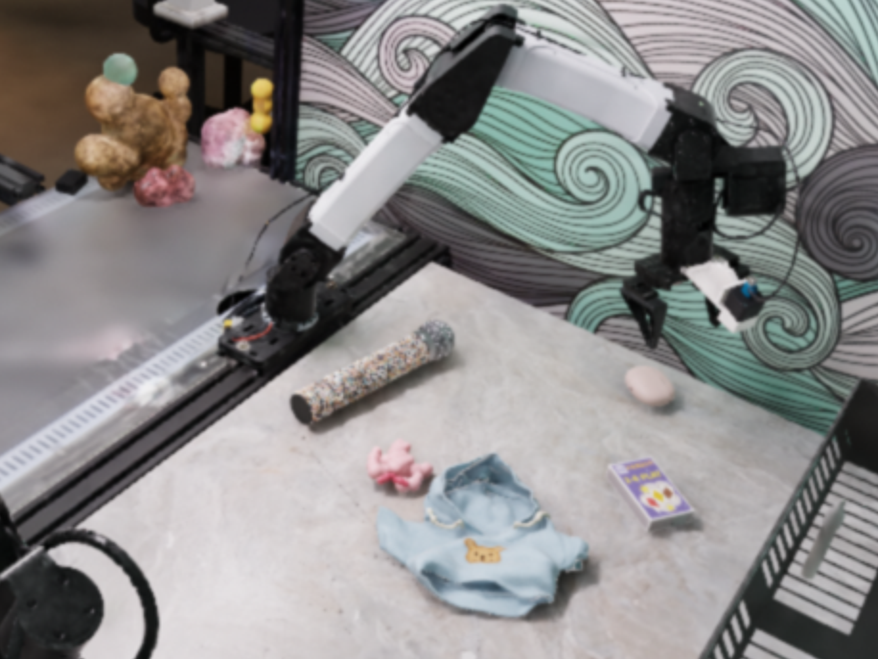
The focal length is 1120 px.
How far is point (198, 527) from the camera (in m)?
1.125
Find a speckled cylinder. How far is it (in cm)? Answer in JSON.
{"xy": [305, 405], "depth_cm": 124.2}
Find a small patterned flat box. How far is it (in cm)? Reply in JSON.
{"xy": [641, 489], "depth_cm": 120.7}
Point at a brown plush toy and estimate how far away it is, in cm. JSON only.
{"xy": [127, 129], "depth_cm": 157.2}
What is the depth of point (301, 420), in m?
1.261
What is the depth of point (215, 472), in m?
1.191
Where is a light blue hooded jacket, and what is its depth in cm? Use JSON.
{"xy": [499, 546], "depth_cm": 112.7}
